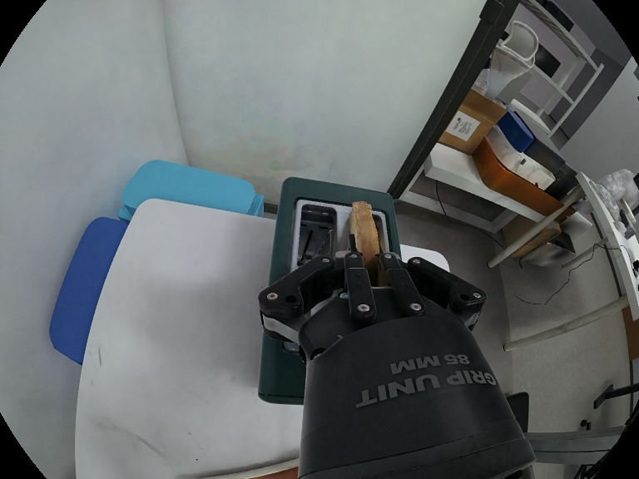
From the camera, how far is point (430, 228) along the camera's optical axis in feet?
3.942

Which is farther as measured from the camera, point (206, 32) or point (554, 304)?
point (554, 304)

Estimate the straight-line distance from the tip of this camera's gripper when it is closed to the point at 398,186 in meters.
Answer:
0.348

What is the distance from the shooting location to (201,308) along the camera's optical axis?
32.2cm

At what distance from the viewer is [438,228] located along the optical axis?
1.215 meters

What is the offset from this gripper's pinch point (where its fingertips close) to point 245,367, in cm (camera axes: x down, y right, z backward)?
(16.6, -13.6, -8.7)

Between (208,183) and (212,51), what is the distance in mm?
375

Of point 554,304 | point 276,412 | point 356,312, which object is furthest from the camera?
point 554,304

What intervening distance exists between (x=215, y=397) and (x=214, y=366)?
45 mm

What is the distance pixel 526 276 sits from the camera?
1202 mm

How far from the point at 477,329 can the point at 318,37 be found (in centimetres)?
127.2

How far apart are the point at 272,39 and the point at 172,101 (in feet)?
1.210

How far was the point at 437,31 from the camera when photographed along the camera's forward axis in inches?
15.10

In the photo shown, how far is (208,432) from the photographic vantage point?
0.238 metres

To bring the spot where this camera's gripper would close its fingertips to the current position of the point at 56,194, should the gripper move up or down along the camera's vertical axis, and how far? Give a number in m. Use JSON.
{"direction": "up", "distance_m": 0.088}

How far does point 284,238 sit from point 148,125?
23.95 inches

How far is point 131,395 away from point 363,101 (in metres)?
0.786

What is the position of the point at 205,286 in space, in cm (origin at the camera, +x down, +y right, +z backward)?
(6.9, -16.9, -33.9)

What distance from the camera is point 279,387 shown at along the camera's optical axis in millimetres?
158

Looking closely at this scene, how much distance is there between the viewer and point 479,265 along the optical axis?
115.3 cm

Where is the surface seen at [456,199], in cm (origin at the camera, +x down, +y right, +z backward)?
(-24.9, 84.4, -137.2)

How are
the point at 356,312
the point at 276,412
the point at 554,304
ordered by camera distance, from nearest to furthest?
the point at 356,312
the point at 276,412
the point at 554,304

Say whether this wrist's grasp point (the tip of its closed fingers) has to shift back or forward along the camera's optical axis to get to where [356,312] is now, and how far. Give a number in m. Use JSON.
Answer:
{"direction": "back", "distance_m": 0.102}

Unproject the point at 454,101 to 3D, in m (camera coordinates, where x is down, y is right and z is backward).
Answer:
(-0.368, 0.362, -0.532)

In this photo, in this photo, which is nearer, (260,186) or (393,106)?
(393,106)

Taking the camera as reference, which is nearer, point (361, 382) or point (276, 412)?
point (361, 382)

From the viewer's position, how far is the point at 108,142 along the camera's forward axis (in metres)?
0.383
